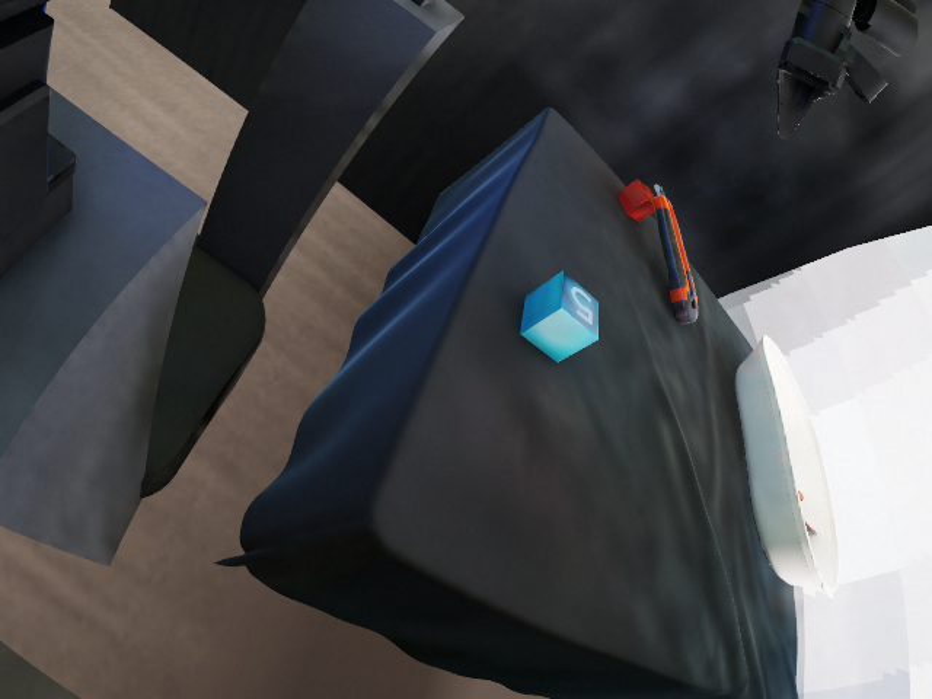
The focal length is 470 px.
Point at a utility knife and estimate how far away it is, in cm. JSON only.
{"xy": [683, 280], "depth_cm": 41.9}
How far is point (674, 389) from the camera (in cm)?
35.2
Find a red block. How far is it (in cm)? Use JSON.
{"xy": [632, 198], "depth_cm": 46.6}
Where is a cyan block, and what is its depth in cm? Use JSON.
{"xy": [573, 313], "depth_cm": 23.1}
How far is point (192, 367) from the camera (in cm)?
60.9
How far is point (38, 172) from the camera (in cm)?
8.2
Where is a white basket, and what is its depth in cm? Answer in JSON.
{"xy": [763, 399], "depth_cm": 40.5}
